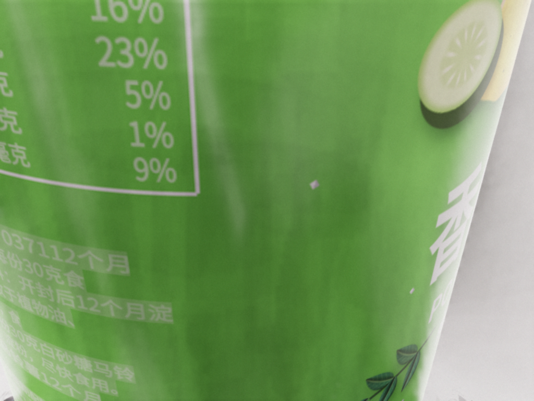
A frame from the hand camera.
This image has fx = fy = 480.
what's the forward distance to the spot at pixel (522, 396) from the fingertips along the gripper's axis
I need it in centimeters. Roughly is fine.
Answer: roughly 3 cm
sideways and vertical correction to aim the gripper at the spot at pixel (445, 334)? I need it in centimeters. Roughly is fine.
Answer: right by 5 cm; up by 0 cm
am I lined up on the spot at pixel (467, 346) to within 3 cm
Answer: no
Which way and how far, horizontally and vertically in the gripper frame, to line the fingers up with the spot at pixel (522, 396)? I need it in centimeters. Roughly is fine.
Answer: right by 8 cm; down by 2 cm
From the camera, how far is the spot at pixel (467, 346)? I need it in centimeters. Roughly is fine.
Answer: roughly 13 cm
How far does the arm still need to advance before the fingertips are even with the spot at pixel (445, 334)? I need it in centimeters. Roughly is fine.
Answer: roughly 3 cm
